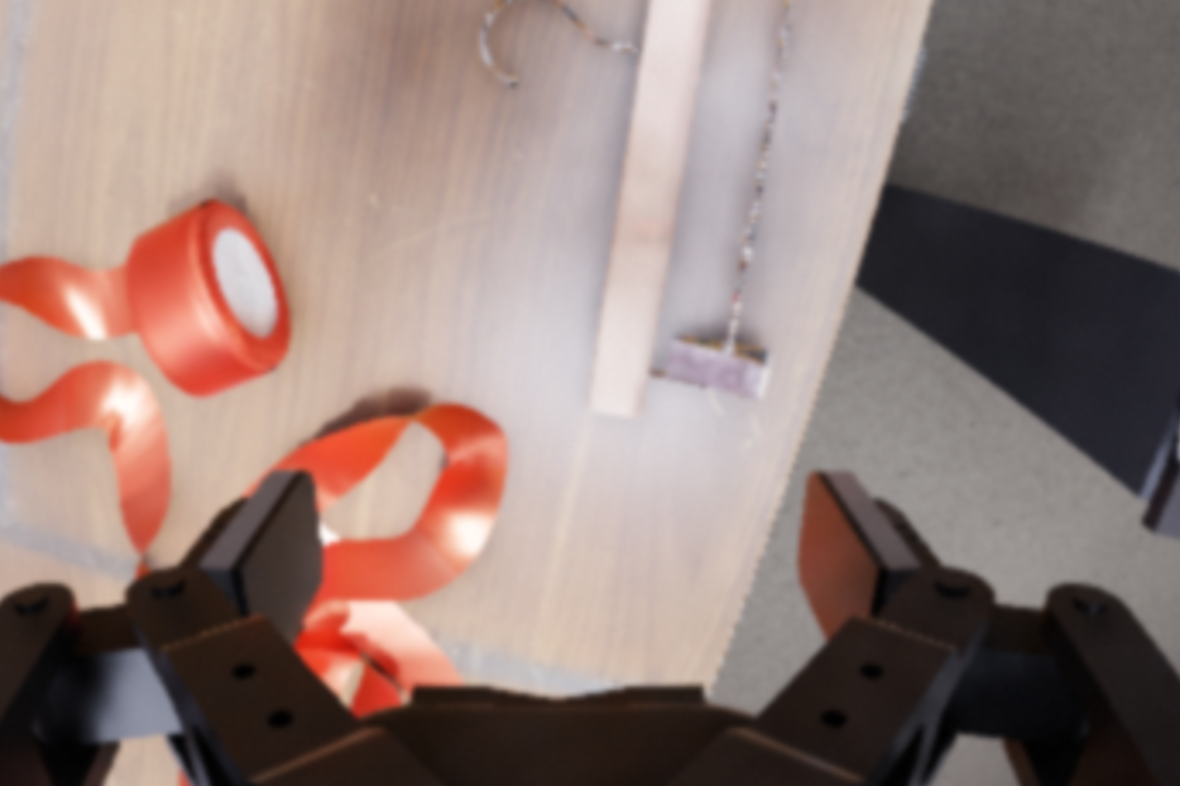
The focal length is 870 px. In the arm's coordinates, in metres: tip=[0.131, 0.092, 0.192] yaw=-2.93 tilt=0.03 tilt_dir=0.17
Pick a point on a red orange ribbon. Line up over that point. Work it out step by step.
Red orange ribbon: pixel (204, 283)
Going straight down, the gripper lands at: (581, 258)
Offset right in the picture ≈ -0.156 m
Offset up in the picture ≈ 0.006 m, after correcting for the viewing angle (in raw pixels, the point is below the landing spot)
Picture right, in the arm's axes = (cos(yaw), sin(yaw)) = (cos(-2.93), sin(-2.93)) = (-0.978, -0.210)
Picture up, in the arm's axes = (-sin(yaw), cos(yaw)) = (0.210, -0.978)
Move = offset right × picture right + offset up × picture up = -0.156 × (-0.978, -0.210) + 0.006 × (0.210, -0.978) = (0.154, 0.027) m
New position = tip + move = (0.131, 0.092) + (0.154, 0.027) = (0.285, 0.119) m
Length of the move = √(0.154² + 0.027²) = 0.156 m
Already lined up (within 0.02 m)? 0.156 ≥ 0.02, so no
